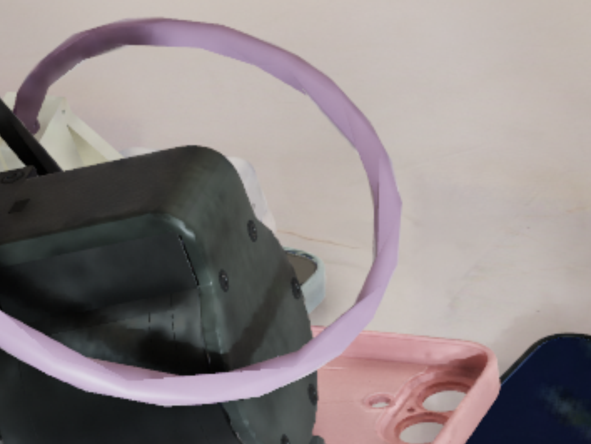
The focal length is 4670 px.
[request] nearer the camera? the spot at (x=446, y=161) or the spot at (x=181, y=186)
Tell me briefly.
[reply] The spot at (x=181, y=186), it seems.
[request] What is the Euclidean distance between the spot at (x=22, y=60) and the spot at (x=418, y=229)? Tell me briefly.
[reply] approx 0.20 m
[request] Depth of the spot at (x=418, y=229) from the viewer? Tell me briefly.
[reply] Its depth is about 1.56 m.
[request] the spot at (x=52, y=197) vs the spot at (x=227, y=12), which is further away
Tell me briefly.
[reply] The spot at (x=227, y=12) lies farther out.
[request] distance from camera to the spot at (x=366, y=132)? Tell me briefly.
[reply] The spot at (x=366, y=132) sits about 1.07 m away.
